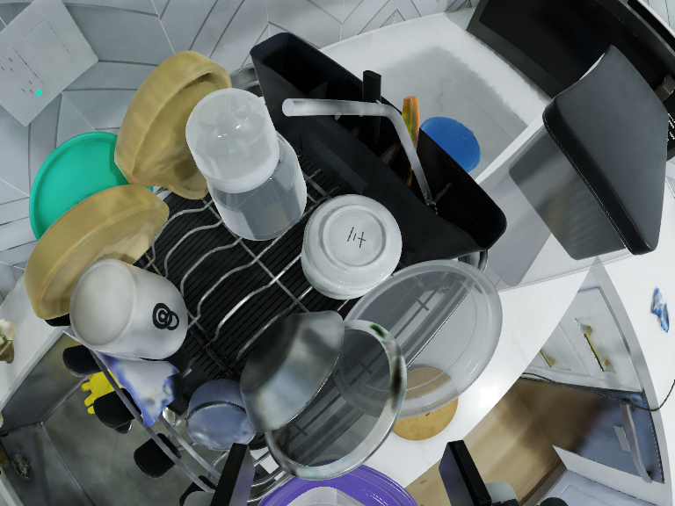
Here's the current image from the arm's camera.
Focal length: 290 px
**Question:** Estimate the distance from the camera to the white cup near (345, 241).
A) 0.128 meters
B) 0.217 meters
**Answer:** B

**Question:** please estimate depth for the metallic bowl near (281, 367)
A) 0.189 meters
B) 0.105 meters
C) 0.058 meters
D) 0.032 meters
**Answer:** A

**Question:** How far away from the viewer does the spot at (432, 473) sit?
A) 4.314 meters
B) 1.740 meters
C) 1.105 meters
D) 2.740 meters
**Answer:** C

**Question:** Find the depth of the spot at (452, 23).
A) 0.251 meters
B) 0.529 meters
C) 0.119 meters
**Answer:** B

